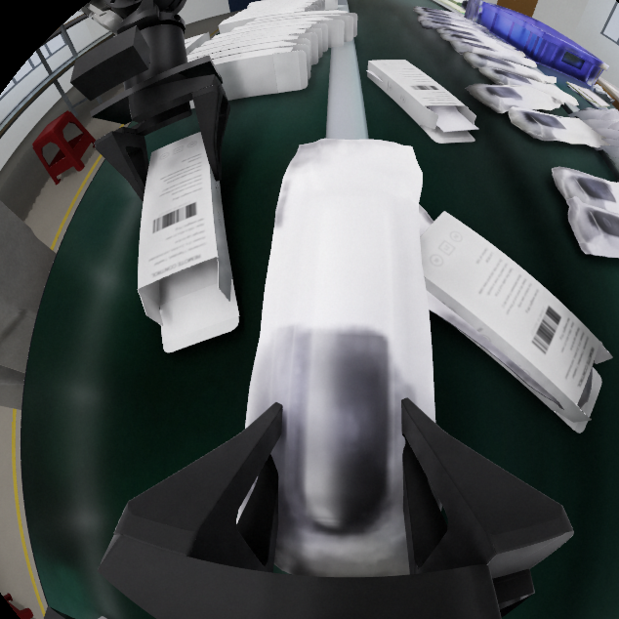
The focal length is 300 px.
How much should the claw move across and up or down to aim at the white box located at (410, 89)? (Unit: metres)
right by 0.077 meters, then up by 0.211 meters

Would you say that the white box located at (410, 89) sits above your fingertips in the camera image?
yes

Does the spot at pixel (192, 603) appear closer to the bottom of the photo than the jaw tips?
yes

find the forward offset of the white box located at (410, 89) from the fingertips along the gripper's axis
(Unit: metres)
approx. 0.292 meters

